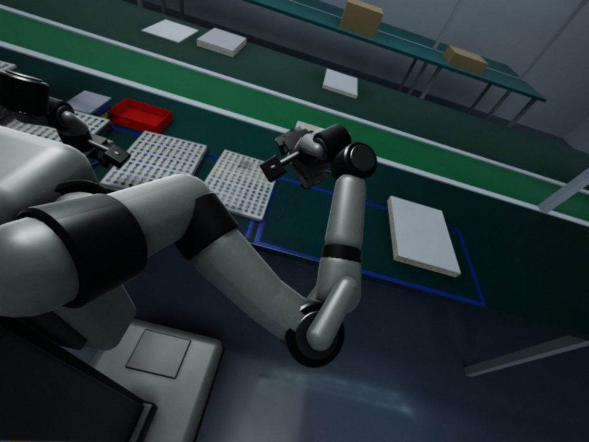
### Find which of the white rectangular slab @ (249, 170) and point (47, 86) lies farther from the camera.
Seen from the camera, of the white rectangular slab @ (249, 170) and point (47, 86) the further one is the white rectangular slab @ (249, 170).

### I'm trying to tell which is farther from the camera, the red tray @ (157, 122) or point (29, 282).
When the red tray @ (157, 122) and point (29, 282) are compared by camera distance, the farther is the red tray @ (157, 122).

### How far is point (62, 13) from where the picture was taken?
In camera coordinates, point (62, 13) has a depth of 60.8in.

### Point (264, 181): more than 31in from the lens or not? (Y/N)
Y.

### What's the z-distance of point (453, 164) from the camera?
Point (453, 164) appears at a camera distance of 58.5in.

